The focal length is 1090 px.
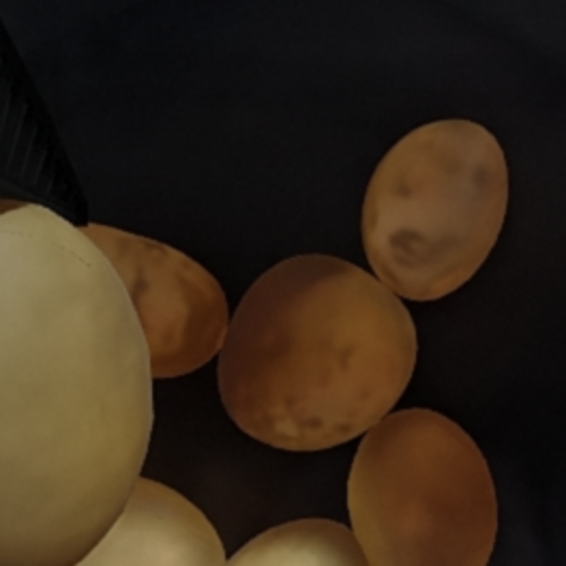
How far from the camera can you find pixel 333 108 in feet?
1.089

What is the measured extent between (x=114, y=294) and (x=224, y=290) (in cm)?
13.9

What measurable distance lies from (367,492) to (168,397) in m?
0.068

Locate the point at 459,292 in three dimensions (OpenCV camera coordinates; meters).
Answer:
(0.051, 0.003, 0.312)

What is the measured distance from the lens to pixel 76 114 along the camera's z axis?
13.58 inches

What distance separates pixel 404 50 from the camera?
1.063ft

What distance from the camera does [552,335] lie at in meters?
0.306

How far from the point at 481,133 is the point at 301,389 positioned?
84 mm

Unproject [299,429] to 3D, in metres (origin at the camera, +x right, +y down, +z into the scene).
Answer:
(0.004, 0.039, 0.290)

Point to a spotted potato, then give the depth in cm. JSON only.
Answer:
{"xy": [425, 239], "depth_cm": 28.5}

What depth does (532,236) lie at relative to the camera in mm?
305

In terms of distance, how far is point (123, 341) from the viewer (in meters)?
0.188

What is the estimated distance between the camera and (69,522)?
19.0cm

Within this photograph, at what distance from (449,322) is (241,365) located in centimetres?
6.4

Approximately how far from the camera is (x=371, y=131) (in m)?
0.330
